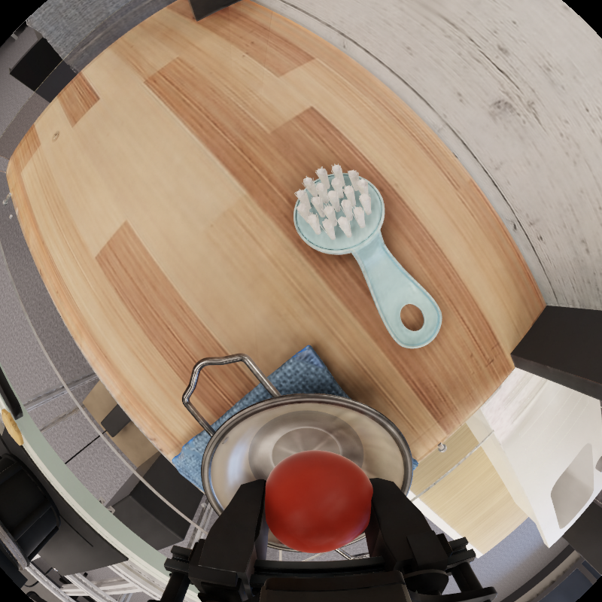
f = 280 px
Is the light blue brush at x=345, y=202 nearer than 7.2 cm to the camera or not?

no

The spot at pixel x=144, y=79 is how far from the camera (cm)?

around 12.5 cm

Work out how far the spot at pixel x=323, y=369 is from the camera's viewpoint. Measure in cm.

around 12.9 cm

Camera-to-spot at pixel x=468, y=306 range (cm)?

around 13.5 cm

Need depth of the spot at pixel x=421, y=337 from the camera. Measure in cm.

around 12.9 cm

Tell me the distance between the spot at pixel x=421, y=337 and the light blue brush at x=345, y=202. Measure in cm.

around 7.6 cm

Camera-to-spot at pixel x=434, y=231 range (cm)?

around 13.3 cm

